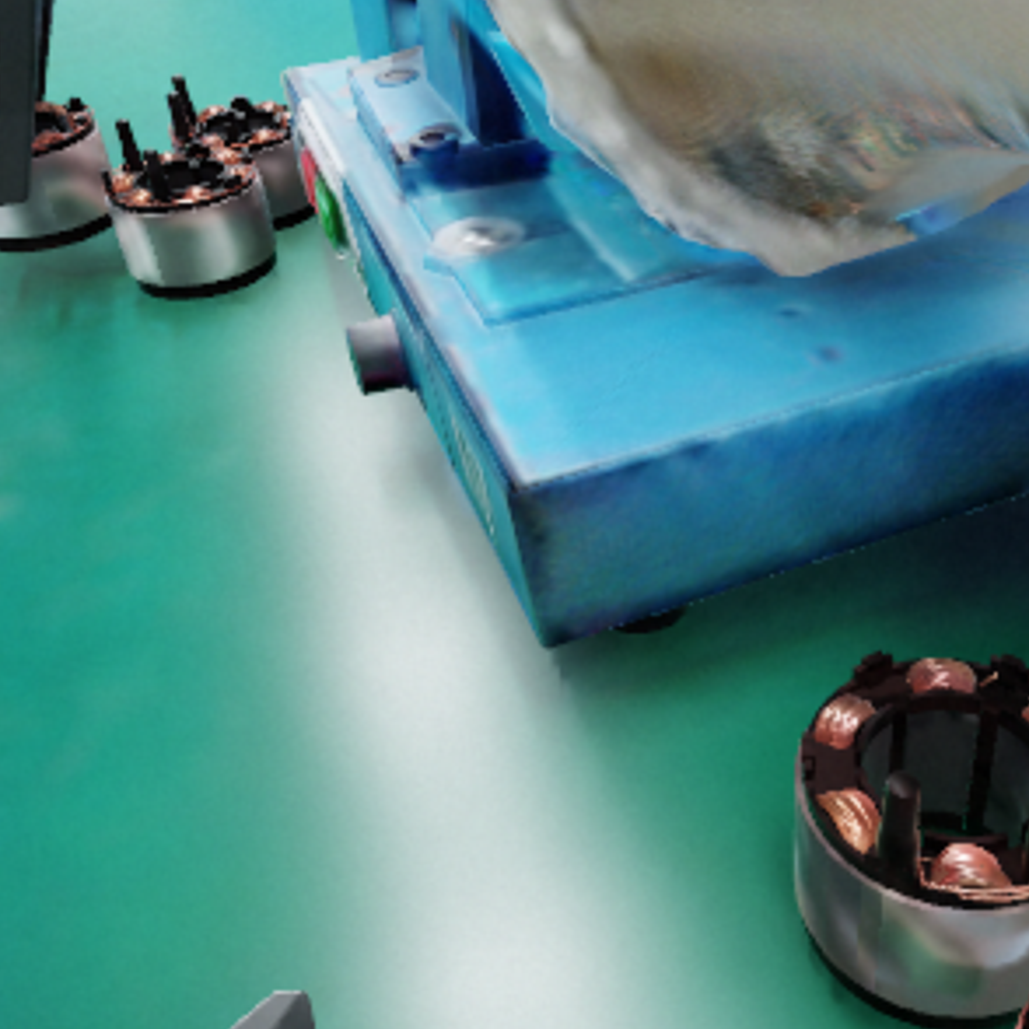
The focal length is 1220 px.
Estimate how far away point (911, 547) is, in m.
0.287
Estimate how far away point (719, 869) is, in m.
0.216
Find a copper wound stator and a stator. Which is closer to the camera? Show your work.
Copper wound stator: at (218, 218), depth ~ 39.6 cm
Stator: at (1006, 747), depth ~ 20.0 cm
Compare the depths: 20.0 < 39.6
Closer to the camera: stator
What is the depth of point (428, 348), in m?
0.262
